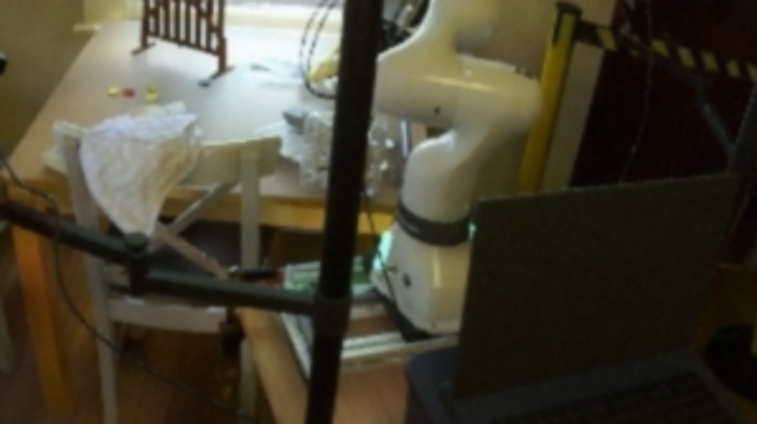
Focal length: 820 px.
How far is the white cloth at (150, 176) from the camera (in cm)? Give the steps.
Physical span ~ 19.5 cm
Edge pixels: (86, 183), (192, 172)
Span in pixels = sqrt((192 - 86)**2 + (183 - 172)**2) = 107 px
Distance = focal length * physical span / span in pixels = 820 * 19.5 / 107 = 149.4 cm
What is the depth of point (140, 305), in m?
1.742
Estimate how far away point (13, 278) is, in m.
2.491
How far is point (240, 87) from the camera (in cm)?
199.1
